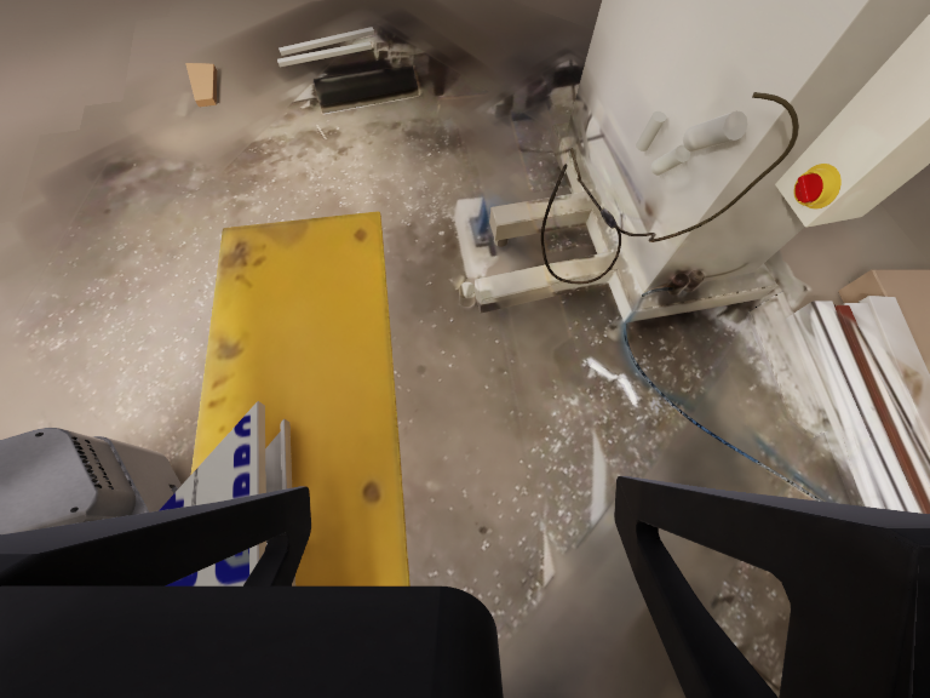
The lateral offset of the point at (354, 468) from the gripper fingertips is 6 cm to the left.
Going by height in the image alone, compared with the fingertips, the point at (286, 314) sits higher.
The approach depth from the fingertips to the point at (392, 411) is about 13 cm.
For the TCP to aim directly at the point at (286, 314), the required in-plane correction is 12 cm to the left and 4 cm up.
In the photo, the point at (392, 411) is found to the left of the gripper.
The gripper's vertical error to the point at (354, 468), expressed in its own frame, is 4 cm down.
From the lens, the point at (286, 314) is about 28 cm away.
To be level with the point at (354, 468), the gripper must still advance 11 cm.
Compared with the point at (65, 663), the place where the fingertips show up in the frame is higher.
